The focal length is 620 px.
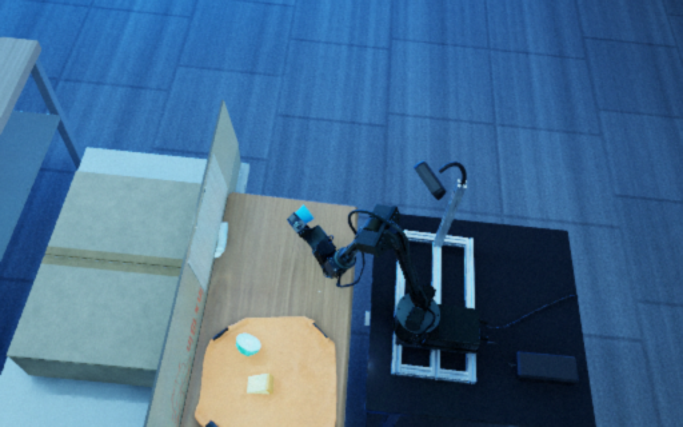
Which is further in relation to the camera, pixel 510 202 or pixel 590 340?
pixel 510 202

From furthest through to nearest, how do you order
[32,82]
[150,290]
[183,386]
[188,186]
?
[32,82] → [188,186] → [150,290] → [183,386]

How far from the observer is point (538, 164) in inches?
108.71

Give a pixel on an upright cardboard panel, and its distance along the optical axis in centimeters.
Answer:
(214,184), 152.8 centimeters

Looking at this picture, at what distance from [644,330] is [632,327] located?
0.149ft

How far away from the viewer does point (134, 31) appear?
3030mm

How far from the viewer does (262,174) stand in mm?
2628

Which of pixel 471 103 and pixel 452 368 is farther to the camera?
pixel 471 103

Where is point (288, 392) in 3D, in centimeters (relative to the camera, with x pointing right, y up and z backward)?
(-11.6, -39.4, -137.0)

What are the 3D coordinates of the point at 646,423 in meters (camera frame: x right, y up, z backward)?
(1.062, -0.732, -2.173)

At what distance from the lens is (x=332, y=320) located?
4.827ft

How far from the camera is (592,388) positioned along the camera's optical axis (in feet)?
7.30

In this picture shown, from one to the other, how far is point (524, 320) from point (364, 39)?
1.98 m

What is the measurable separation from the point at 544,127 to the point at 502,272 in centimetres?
149.2

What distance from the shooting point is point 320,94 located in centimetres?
289.6

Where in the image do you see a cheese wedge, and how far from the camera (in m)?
(264, 379), 1.355 m

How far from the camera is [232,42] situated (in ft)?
9.97

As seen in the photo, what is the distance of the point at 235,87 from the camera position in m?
2.88

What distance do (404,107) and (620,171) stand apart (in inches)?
39.52
